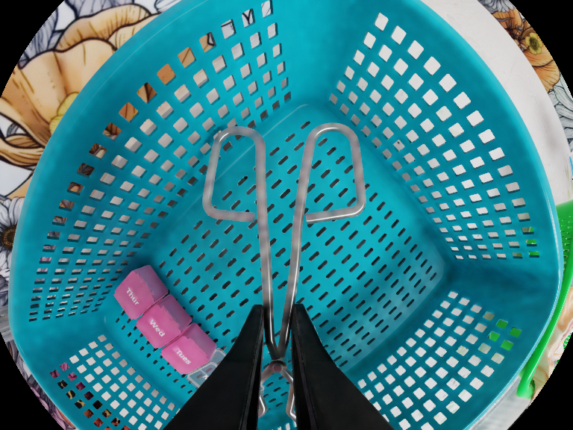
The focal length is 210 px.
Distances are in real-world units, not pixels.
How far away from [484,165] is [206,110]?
0.146m

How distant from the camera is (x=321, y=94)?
0.132m

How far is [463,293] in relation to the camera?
123 millimetres

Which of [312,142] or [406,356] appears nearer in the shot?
[312,142]

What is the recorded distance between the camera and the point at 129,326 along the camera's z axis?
0.465ft

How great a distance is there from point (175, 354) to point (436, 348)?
0.636 ft

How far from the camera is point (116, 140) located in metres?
0.065

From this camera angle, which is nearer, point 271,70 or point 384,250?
point 271,70

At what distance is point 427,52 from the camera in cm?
6.0

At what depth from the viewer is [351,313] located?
0.145 metres

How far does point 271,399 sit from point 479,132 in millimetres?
246

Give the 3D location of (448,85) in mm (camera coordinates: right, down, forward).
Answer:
(175, -141, 154)

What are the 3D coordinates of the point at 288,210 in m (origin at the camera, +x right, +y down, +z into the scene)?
(0.001, -0.003, 0.145)

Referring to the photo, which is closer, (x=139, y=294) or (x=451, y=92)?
(x=451, y=92)

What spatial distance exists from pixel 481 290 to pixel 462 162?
0.350ft

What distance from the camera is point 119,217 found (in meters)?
0.095

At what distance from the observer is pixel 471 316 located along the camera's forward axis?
0.104 metres

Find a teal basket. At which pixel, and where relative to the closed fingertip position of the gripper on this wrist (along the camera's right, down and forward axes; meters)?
[319, 43], offset (0.023, -0.145, -0.001)
